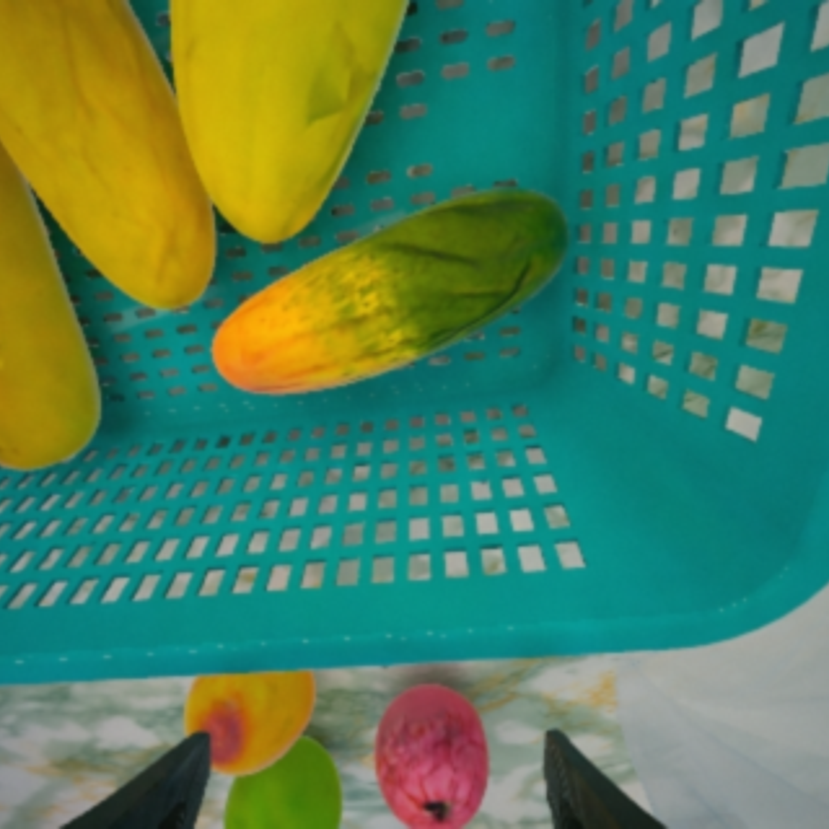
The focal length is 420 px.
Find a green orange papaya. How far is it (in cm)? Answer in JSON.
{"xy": [379, 288], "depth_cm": 12.0}
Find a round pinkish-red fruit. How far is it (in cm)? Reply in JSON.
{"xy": [449, 768], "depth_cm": 22.1}
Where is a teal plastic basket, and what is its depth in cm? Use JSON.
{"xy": [731, 542], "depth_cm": 10.3}
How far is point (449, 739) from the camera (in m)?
0.230
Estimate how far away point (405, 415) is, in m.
0.178
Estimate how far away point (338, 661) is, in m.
0.110
